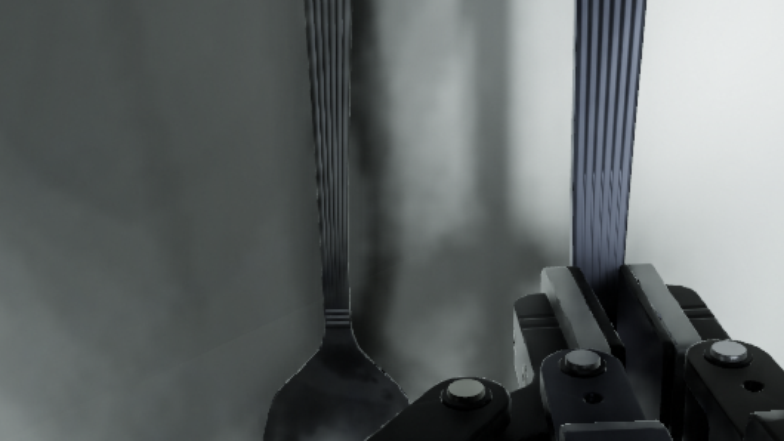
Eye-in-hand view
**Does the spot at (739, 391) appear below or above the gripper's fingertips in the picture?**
Below.

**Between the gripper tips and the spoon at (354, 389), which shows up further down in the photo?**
The spoon at (354, 389).

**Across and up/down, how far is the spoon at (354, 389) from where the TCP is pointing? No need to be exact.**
Left by 5 centimetres and down by 4 centimetres.

